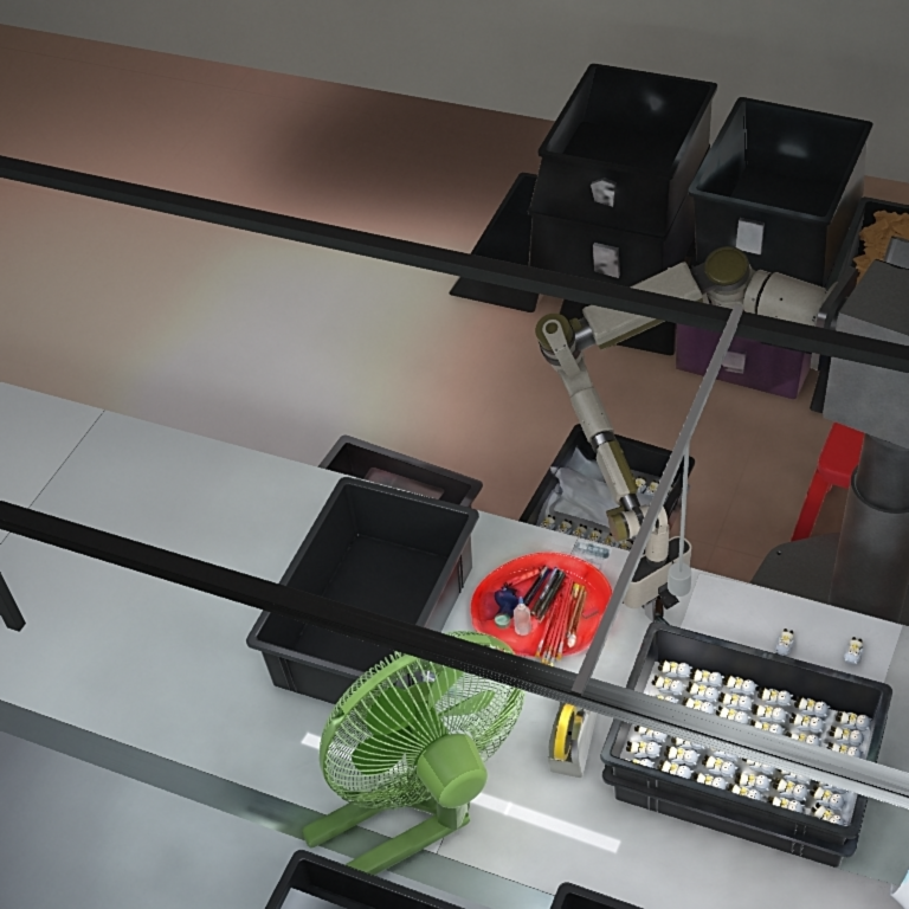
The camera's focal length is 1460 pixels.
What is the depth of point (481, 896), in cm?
259.6
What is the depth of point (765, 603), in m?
2.969
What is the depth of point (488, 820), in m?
2.691
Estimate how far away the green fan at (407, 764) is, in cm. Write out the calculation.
Real span ≈ 28.4 cm
Edges: (324, 725), (475, 797)
Apparent span = √((475 − 324)² + (797 − 725)²) = 167 px
Distance = focal length × real span / apparent span = 1460 × 28.4 / 167 = 248.3 cm
